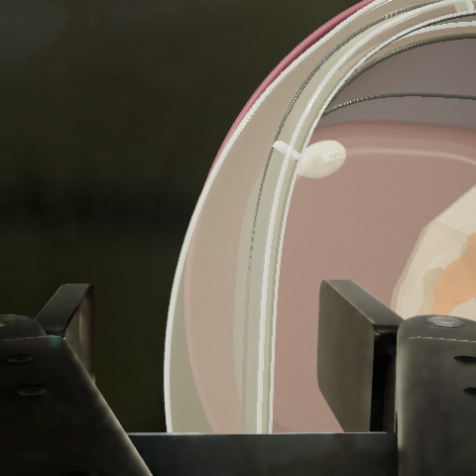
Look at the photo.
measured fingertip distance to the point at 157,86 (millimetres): 92
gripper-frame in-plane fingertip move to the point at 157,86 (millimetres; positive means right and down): (-11, -54)
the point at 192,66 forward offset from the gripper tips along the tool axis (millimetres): 76
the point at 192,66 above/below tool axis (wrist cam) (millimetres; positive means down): -60
